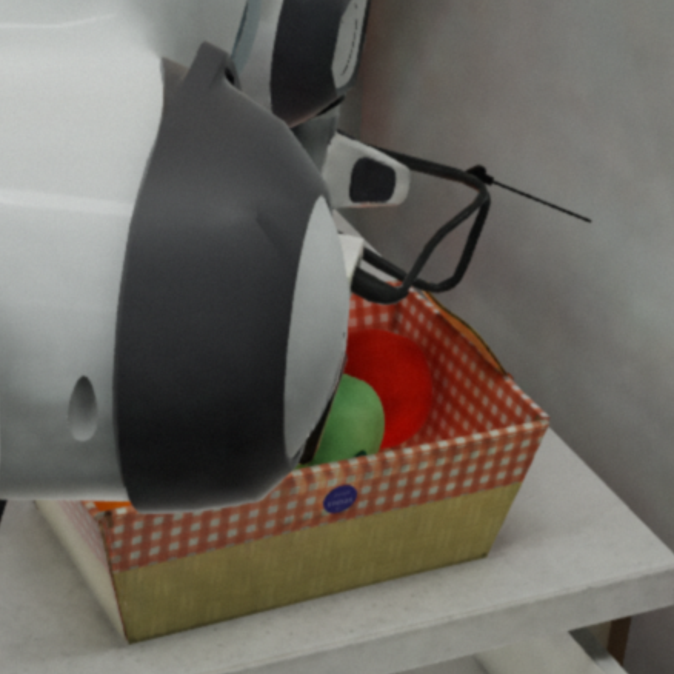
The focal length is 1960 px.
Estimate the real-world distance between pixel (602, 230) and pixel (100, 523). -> 46.8 cm
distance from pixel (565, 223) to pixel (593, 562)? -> 29.5 cm
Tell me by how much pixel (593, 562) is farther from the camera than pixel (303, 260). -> 63.6 cm
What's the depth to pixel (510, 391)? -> 109.0 cm
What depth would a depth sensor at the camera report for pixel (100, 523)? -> 95.5 cm
